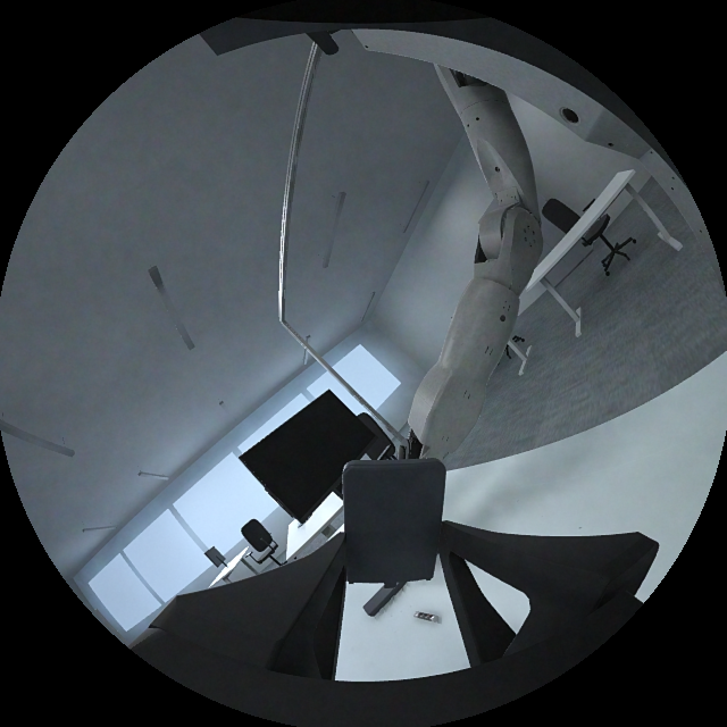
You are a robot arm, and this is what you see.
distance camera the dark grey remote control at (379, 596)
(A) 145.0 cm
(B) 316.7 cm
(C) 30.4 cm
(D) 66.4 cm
C

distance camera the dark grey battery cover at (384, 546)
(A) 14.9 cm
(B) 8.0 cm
B

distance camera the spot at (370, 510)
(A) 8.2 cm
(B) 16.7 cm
A

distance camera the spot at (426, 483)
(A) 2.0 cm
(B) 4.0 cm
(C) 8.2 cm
C

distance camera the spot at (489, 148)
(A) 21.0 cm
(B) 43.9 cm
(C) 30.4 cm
C

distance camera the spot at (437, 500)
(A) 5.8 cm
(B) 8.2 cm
B

